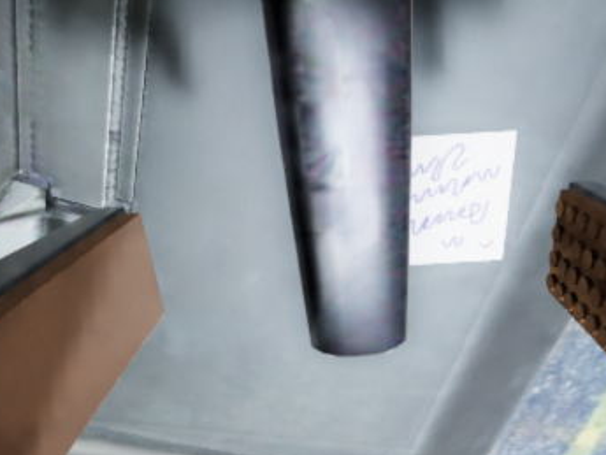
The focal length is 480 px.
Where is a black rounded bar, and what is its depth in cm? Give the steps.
Pixel: (324, 88)
Endpoints: (270, 72), (412, 63)
Apparent size = sqrt((412 - 270)**2 + (72 - 63)**2) = 142 px
Actual size ~ 4.4 cm
Distance from the camera = focal length * actual size / apparent size = 480 * 4.4 / 142 = 14.9 cm
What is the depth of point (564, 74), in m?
0.166
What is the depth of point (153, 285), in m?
0.086
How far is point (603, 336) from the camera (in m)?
0.071
